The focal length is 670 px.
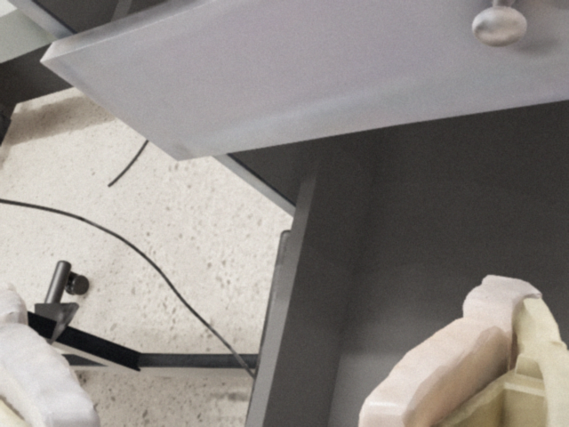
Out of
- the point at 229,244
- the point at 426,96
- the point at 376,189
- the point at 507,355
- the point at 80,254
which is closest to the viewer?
the point at 507,355

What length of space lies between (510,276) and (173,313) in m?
0.943

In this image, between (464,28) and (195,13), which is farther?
(195,13)

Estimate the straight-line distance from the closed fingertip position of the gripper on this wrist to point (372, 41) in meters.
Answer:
0.225

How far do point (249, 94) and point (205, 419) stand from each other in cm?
91.7

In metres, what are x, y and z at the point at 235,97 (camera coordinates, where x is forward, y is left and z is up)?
(0.449, 0.033, 0.078)

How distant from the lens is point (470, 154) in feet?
2.139

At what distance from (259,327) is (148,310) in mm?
319

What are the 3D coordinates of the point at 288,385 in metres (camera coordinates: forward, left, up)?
(0.570, -0.003, -0.147)

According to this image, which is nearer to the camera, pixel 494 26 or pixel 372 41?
pixel 494 26

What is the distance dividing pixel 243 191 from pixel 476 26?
115.0 cm

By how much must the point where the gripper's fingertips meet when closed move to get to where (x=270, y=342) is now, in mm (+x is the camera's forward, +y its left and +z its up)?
(388, 3, -86)

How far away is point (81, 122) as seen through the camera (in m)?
1.995

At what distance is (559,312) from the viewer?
0.537 metres

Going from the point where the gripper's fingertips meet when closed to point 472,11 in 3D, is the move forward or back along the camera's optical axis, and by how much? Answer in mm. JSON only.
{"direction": "forward", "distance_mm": 144}

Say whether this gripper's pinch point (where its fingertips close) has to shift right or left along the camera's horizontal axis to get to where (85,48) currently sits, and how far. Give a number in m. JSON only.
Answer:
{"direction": "left", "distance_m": 0.121}

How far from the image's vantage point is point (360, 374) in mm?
617

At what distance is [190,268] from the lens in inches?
56.34

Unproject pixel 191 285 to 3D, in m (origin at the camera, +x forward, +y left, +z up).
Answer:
(1.406, 0.196, -0.151)

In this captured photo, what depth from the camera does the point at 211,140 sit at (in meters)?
0.513

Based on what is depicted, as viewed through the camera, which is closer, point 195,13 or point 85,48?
point 195,13

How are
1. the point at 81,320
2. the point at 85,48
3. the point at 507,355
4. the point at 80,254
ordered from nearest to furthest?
the point at 507,355 → the point at 85,48 → the point at 81,320 → the point at 80,254

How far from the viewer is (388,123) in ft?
1.435

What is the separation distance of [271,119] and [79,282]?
4.066 ft

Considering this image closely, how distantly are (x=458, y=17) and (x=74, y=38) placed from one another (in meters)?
0.258

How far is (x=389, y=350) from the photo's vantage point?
0.610 m

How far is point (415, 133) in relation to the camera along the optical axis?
2.307 ft
